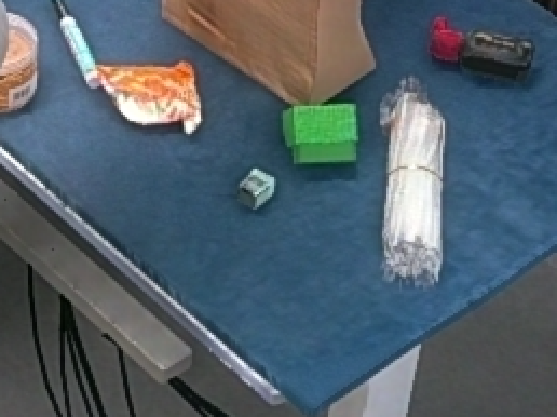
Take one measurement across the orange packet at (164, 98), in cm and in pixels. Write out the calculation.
Real span ≈ 8.7 cm
Edges: (112, 100), (198, 97)
Span in the image = √((198 - 112)² + (100 - 97)²) = 86 px
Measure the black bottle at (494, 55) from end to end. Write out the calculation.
Real span ≈ 7.6 cm
Edges: (458, 47), (530, 63)
Span in the image = √((530 - 458)² + (63 - 47)²) = 74 px
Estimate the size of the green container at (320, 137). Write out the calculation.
Real span ≈ 7.2 cm
Edges: (285, 136), (357, 132)
Span in the image = √((357 - 285)² + (136 - 132)²) = 72 px
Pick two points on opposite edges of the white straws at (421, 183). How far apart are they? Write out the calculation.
Real span ≈ 5.3 cm
Edges: (386, 183), (442, 184)
Span in the image = √((442 - 386)² + (184 - 183)²) = 56 px
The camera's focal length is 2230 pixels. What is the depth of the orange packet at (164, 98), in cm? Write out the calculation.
Distance = focal length · real span / span in the image = 2230 · 8.7 / 86 = 225.6 cm
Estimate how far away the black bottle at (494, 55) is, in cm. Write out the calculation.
Distance = focal length · real span / span in the image = 2230 · 7.6 / 74 = 229.0 cm
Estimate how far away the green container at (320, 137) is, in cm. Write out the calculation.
Distance = focal length · real span / span in the image = 2230 · 7.2 / 72 = 223.0 cm
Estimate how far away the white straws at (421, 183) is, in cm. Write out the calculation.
Distance = focal length · real span / span in the image = 2230 · 5.3 / 56 = 211.1 cm
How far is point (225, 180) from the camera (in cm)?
220.4
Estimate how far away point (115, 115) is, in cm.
227.4
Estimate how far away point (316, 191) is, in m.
2.194
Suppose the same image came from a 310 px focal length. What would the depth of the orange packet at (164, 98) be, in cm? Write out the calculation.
Distance = focal length · real span / span in the image = 310 · 8.7 / 86 = 31.4 cm
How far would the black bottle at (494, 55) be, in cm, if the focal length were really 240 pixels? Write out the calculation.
Distance = focal length · real span / span in the image = 240 · 7.6 / 74 = 24.6 cm
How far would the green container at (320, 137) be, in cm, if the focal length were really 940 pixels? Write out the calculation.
Distance = focal length · real span / span in the image = 940 · 7.2 / 72 = 94.0 cm
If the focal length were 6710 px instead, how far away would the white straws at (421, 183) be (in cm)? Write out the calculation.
Distance = focal length · real span / span in the image = 6710 · 5.3 / 56 = 635.1 cm
